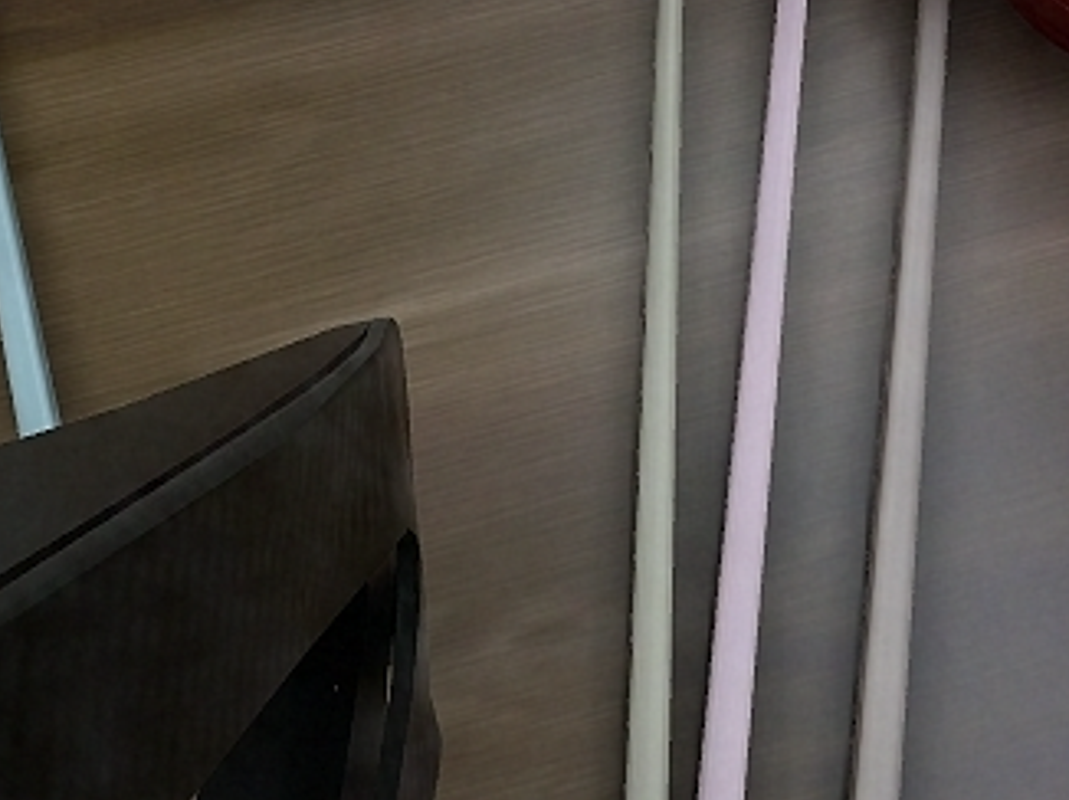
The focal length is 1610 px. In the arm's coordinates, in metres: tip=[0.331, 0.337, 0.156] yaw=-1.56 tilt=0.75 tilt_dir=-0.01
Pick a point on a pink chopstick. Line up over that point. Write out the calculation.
Pink chopstick: at (746, 516)
Spot straight below the gripper: (653, 649)
Gap right in the picture ≈ 0.016 m
Gap up in the picture ≈ 0.022 m
Picture right, in the arm's axes = (cos(yaw), sin(yaw)) = (cos(-1.56), sin(-1.56)) = (0.011, -1.000)
Picture up, in the arm's axes = (-sin(yaw), cos(yaw)) = (1.000, 0.011)
Move = gap right × picture right + gap up × picture up = 0.016 × (0.011, -1.000) + 0.022 × (1.000, 0.011) = (0.022, -0.016) m
Goal = tip + move = (0.331, 0.337) + (0.022, -0.016) = (0.353, 0.321) m
Length of the move = √(0.022² + (-0.016)²) = 0.027 m
Already lined up (within 0.02 m)? 0.027 ≥ 0.02, so no
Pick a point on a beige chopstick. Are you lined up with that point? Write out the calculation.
Beige chopstick: at (913, 293)
Spot straight below the gripper: (653, 649)
Gap right in the picture ≈ 0.047 m
Gap up in the picture ≈ 0.061 m
Picture right, in the arm's axes = (cos(yaw), sin(yaw)) = (cos(-1.56), sin(-1.56)) = (0.011, -1.000)
Picture up, in the arm's axes = (-sin(yaw), cos(yaw)) = (1.000, 0.011)
Move = gap right × picture right + gap up × picture up = 0.047 × (0.011, -1.000) + 0.061 × (1.000, 0.011) = (0.062, -0.046) m
Goal = tip + move = (0.331, 0.337) + (0.062, -0.046) = (0.393, 0.291) m
Length of the move = √(0.062² + (-0.046)²) = 0.077 m
Lined up (within 0.02 m)? 0.077 ≥ 0.02, so no
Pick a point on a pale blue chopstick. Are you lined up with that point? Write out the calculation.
Pale blue chopstick: at (18, 319)
Spot straight below the gripper: (653, 649)
Gap right in the picture ≈ -0.111 m
Gap up in the picture ≈ 0.056 m
Picture right, in the arm's axes = (cos(yaw), sin(yaw)) = (cos(-1.56), sin(-1.56)) = (0.011, -1.000)
Picture up, in the arm's axes = (-sin(yaw), cos(yaw)) = (1.000, 0.011)
Move = gap right × picture right + gap up × picture up = -0.111 × (0.011, -1.000) + 0.056 × (1.000, 0.011) = (0.055, 0.112) m
Goal = tip + move = (0.331, 0.337) + (0.055, 0.112) = (0.386, 0.449) m
Length of the move = √(0.055² + 0.112²) = 0.125 m
Lined up (within 0.02 m)? 0.125 ≥ 0.02, so no
